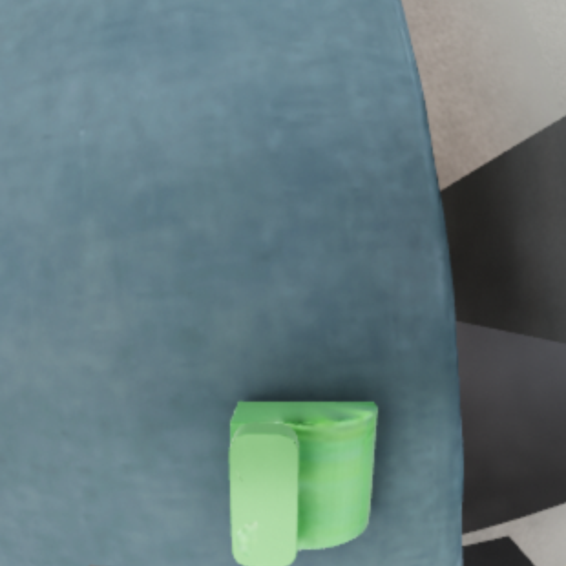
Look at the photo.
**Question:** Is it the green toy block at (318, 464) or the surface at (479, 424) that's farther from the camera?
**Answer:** the surface at (479, 424)

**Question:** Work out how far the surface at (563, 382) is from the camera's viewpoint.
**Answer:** 77.0 centimetres

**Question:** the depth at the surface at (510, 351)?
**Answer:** 77.1 centimetres

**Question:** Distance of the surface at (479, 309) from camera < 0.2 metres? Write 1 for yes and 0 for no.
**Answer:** 0

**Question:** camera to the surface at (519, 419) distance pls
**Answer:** 77.0 centimetres

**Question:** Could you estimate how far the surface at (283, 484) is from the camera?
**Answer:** 16.5 centimetres

